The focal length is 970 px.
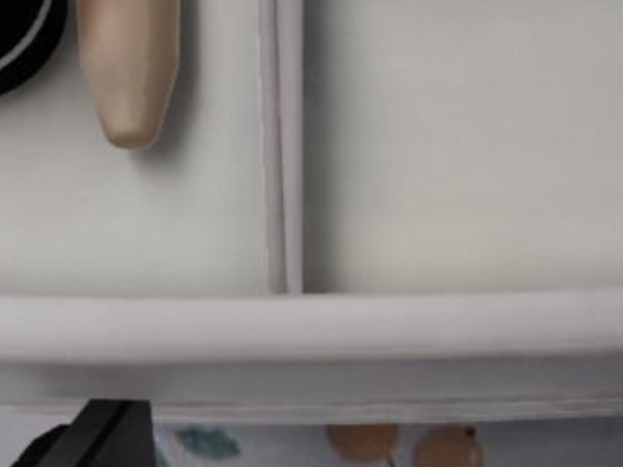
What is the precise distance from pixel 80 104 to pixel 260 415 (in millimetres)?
125

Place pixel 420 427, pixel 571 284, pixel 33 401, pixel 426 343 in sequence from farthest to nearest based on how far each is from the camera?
pixel 420 427
pixel 33 401
pixel 571 284
pixel 426 343

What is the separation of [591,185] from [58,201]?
7.1 centimetres

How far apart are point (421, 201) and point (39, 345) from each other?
52mm

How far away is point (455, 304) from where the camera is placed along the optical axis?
0.328 feet

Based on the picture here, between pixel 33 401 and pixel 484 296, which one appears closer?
pixel 484 296

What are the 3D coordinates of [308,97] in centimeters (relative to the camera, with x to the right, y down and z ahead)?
(0.0, -1.8, 13.2)

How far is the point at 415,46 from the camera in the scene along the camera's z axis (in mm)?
132

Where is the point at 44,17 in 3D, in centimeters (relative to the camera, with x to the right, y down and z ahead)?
(-3.4, -2.7, 12.6)

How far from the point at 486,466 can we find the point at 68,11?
21.1cm

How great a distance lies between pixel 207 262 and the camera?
0.421 feet

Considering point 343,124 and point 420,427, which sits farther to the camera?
point 420,427

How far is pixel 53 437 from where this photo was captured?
142 mm

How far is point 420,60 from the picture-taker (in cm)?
13.1

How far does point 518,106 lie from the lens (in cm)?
12.9

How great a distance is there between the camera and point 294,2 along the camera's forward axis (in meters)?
0.120

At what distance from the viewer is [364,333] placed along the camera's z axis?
100 millimetres
